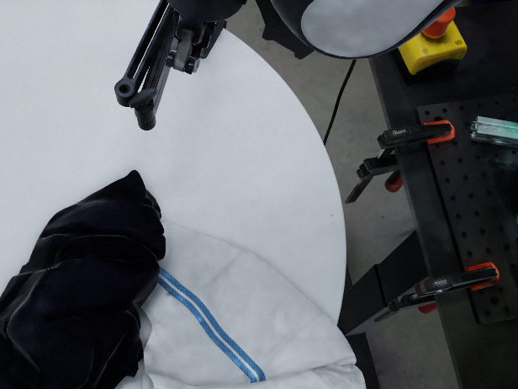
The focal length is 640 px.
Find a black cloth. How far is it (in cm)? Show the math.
Location: (104, 284)
Edges: (17, 275), (143, 302)
Span in pixels = √((143 - 17)² + (302 - 275)²) = 129 px
True span ≈ 18.2 cm
Depth = focal length × true span / span in pixels = 640 × 18.2 / 129 = 90.3 cm
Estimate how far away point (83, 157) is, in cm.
100.9
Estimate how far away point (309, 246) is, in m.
0.977
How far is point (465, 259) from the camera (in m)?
0.819
